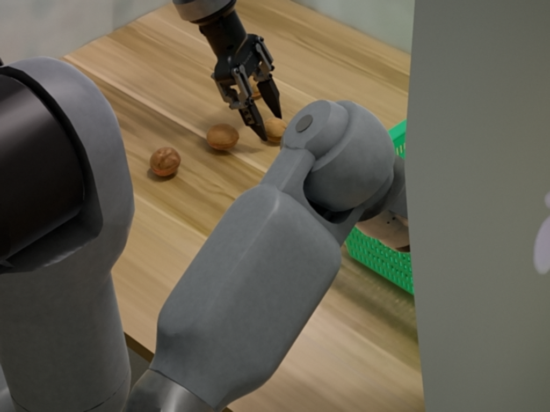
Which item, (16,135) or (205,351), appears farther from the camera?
(205,351)

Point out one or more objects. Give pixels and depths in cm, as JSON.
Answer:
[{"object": "brown walnut", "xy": [222, 133], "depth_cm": 153.8}]

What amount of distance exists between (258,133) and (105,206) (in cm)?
82.0

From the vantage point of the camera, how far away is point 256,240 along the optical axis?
3.169 feet

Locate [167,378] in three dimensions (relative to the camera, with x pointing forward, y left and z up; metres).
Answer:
(0.951, 0.087, -0.139)

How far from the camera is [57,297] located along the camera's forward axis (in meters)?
0.746

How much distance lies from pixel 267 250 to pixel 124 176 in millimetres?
248

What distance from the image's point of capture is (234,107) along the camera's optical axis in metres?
1.503

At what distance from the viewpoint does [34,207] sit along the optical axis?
2.279 ft

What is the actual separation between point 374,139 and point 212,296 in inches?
7.73

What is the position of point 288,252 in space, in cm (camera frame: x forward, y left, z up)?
(97.9, -1.1, -3.9)

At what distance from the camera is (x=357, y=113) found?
3.332 feet

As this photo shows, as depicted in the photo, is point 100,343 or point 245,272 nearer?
point 100,343

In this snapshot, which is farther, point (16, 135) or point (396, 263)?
point (396, 263)

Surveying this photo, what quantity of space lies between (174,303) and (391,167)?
8.78 inches

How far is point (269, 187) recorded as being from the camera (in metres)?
0.997

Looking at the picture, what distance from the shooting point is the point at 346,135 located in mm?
1003

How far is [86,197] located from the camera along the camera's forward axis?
0.737 metres
